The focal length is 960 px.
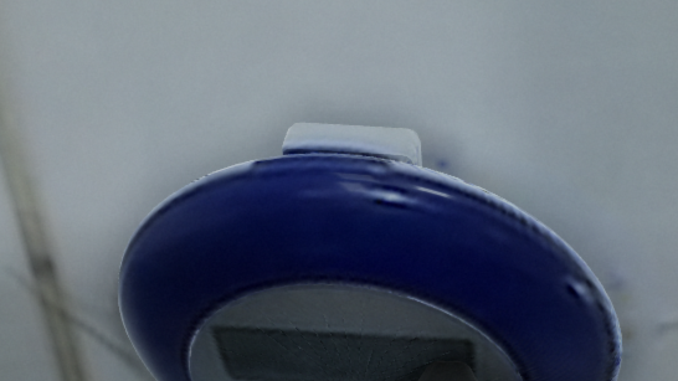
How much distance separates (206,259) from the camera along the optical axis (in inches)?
4.26

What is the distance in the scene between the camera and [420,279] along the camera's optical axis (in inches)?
4.01

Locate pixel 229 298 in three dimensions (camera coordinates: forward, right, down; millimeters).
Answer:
(109, -12, 12)

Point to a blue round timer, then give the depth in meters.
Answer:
(248, 256), 0.105 meters

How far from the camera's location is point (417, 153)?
0.10 meters

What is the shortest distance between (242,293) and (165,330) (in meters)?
0.01

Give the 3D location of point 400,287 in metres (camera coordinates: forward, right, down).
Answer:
(0.103, 0.007, 0.010)

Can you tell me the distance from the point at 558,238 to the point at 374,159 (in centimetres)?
2.2

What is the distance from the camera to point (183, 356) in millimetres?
119

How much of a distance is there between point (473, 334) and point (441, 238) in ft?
0.04

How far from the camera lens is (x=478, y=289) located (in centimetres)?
10.2

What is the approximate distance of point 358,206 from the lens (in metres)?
0.10

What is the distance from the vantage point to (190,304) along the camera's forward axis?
11.2 cm

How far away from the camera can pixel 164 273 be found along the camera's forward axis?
11.2cm
